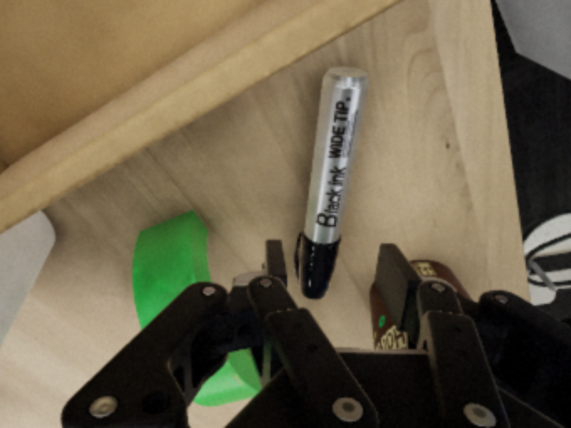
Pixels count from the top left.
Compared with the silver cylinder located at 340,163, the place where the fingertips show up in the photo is lower.
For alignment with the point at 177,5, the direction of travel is left.
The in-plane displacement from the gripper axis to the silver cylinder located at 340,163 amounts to 0.7 centimetres to the right and 3.9 centimetres up.
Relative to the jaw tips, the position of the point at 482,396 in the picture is lower.
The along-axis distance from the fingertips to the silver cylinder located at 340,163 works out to 2.4 centimetres.
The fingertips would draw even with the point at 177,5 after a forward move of 2.5 centimetres.
